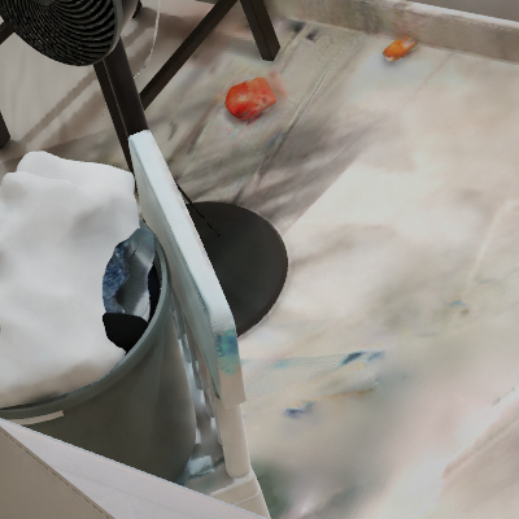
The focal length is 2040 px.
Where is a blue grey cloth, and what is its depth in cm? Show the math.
Location: (127, 271)
Opposite edges: (106, 267), (149, 273)
Apparent size = sqrt((149 - 106)**2 + (273 - 267)**2) = 43 px
True size ~ 5.2 cm
Distance from the camera = focal length * true size / apparent size = 2040 * 5.2 / 43 = 246.7 cm
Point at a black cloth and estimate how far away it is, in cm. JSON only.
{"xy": [122, 337], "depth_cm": 242.2}
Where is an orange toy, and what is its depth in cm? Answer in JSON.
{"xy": [398, 51], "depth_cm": 351.0}
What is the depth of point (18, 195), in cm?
246.8
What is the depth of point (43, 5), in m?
2.877
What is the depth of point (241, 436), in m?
2.592
